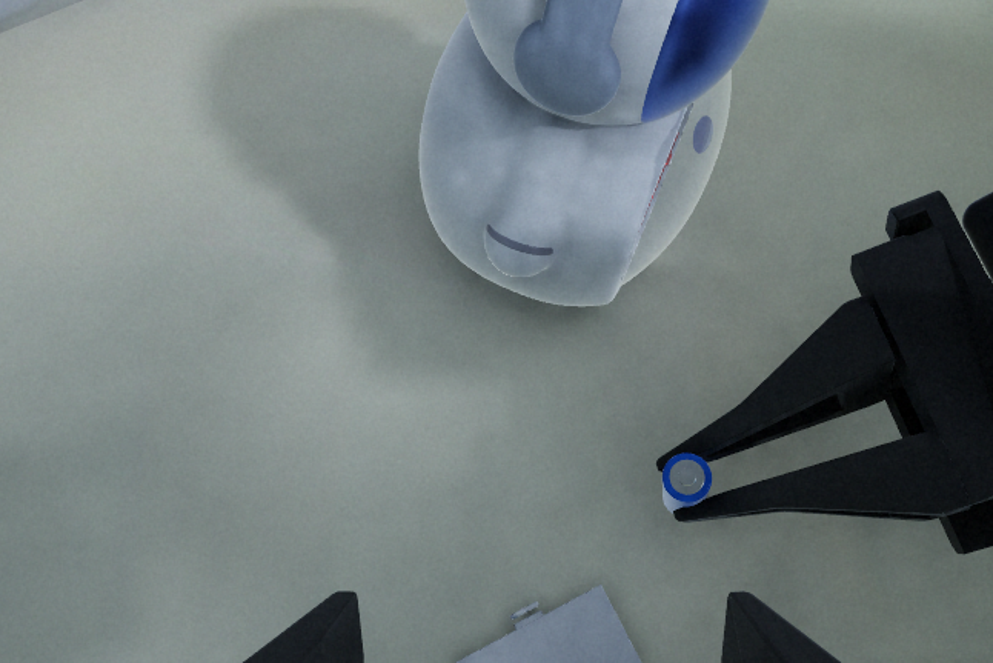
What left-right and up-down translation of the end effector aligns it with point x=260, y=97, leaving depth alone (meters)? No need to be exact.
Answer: Left 0.14 meters, up 0.05 meters.
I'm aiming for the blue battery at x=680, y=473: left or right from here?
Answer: Right.
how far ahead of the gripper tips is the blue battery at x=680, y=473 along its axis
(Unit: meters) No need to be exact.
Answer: 0.11 meters.
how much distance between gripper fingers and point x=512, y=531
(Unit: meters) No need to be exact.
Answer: 0.19 meters.
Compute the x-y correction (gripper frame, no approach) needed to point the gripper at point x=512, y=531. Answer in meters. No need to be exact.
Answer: Left 0.01 meters, down 0.10 meters.
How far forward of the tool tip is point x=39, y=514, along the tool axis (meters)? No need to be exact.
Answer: 0.15 meters.
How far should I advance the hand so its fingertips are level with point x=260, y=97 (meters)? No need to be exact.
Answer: 0.30 meters.
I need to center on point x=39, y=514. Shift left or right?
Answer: Left.
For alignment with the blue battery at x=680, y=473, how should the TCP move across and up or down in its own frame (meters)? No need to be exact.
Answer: Right 0.04 meters, down 0.04 meters.
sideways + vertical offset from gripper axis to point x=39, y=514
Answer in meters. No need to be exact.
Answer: Left 0.18 meters, down 0.09 meters.
